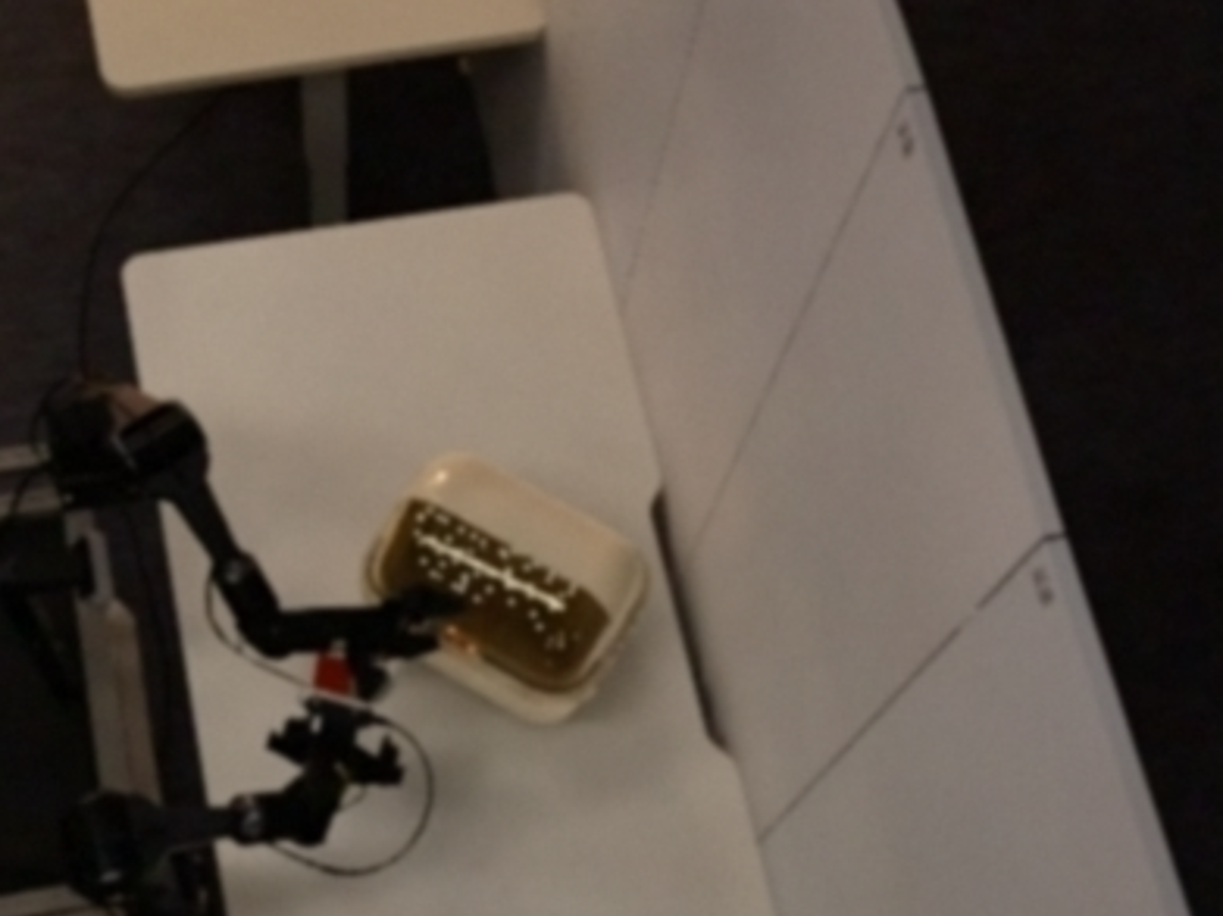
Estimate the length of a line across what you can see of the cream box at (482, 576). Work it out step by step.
Real size ≈ 34.3 cm
Edges: (384, 520), (617, 653)
Size in the image = √((617 - 384)² + (653 - 520)²) = 268 px
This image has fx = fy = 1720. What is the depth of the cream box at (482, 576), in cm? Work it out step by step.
Depth = focal length × real size / size in the image = 1720 × 34.3 / 268 = 220.1 cm
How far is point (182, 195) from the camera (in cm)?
340.0
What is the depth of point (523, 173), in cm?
305.5
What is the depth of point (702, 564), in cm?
231.7
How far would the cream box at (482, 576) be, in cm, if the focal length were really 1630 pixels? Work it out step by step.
Depth = focal length × real size / size in the image = 1630 × 34.3 / 268 = 208.6 cm
